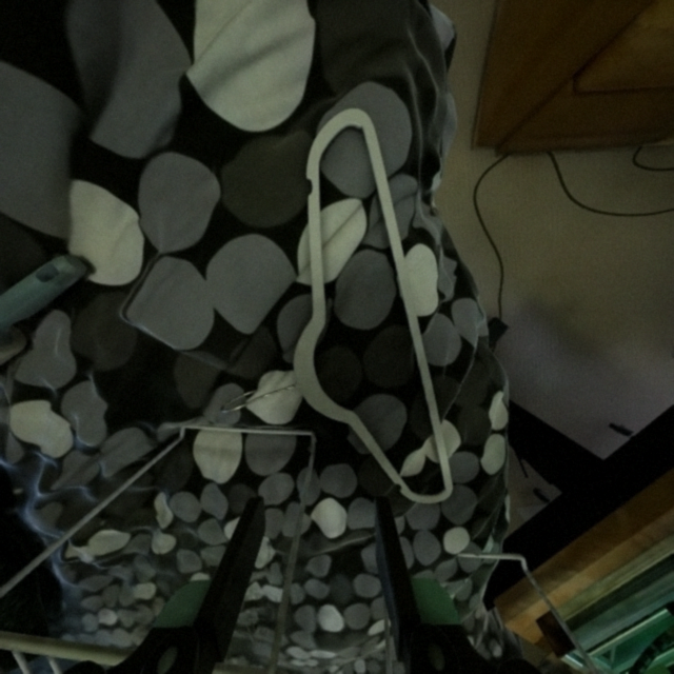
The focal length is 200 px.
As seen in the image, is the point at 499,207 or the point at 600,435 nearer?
the point at 499,207

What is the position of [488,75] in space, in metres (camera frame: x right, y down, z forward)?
(0.554, -0.959, 0.726)

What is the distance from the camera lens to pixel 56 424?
25.4cm

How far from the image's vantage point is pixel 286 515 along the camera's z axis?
29.5 centimetres

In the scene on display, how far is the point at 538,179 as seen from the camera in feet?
2.790

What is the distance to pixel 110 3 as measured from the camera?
145mm

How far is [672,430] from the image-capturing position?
335mm

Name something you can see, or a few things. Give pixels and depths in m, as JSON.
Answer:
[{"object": "white wire rack", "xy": [4, 590], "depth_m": 0.156}, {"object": "wire shelf", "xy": [560, 621], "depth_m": 0.241}, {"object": "lint roller", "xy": [37, 298], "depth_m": 0.204}, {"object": "white hanger", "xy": [305, 348], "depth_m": 0.205}]

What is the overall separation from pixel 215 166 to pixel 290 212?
0.092m

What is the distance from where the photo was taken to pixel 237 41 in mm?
160

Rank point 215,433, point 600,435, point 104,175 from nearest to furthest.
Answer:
1. point 104,175
2. point 215,433
3. point 600,435

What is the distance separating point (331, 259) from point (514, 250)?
113.5 cm

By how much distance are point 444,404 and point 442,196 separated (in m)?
1.007

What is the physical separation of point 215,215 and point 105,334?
190 mm

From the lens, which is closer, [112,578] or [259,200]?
[259,200]

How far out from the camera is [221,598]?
0.062 m

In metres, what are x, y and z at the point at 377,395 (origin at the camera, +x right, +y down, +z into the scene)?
(0.052, 0.075, 0.254)

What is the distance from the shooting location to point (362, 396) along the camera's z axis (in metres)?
0.257
